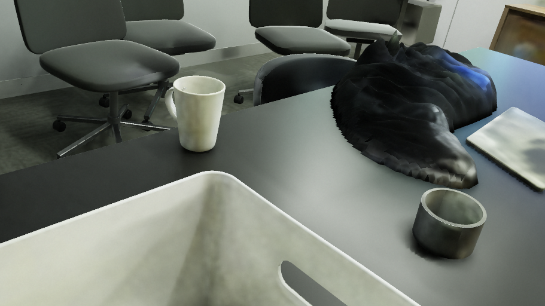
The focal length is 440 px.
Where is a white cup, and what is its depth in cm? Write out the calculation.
Position in the image: (204, 113)
Opposite edges: (185, 148), (197, 75)
Size in the image = √((197 - 185)² + (148 - 75)²) = 74 px
Physical size ≈ 12.3 cm
Distance from the camera = focal length × physical size / size in the image = 440 × 12.3 / 74 = 73.1 cm
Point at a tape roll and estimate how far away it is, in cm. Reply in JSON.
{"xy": [448, 223], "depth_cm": 55.0}
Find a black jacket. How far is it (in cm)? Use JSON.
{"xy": [413, 135], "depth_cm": 78.1}
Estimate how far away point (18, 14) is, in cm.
176.2
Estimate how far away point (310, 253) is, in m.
0.33
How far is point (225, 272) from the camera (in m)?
0.42
